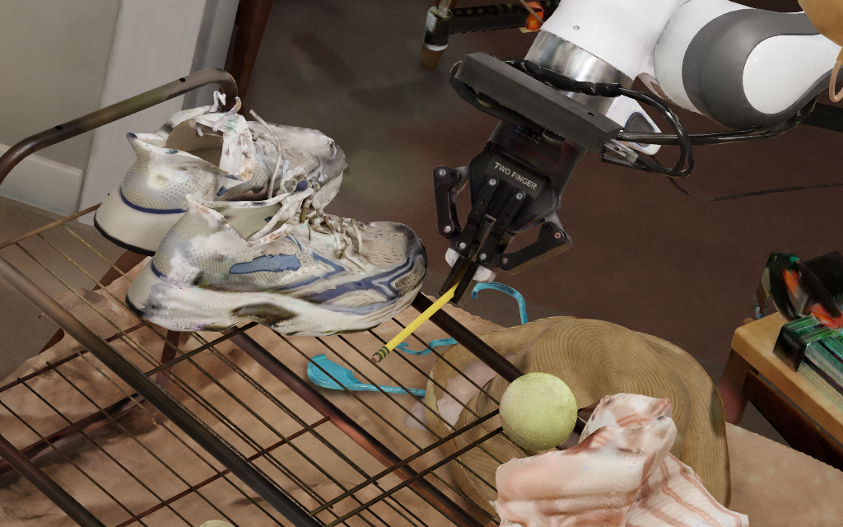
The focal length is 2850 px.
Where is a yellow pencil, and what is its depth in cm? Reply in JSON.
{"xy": [414, 325], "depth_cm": 229.1}
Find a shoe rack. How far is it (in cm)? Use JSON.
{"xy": [66, 505], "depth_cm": 241.7}
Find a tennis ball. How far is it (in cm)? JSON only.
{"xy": [537, 403], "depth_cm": 232.2}
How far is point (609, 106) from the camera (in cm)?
232.2
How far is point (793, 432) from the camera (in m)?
3.121
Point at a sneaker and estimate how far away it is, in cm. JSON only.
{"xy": [348, 267], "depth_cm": 239.6}
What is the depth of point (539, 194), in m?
2.330
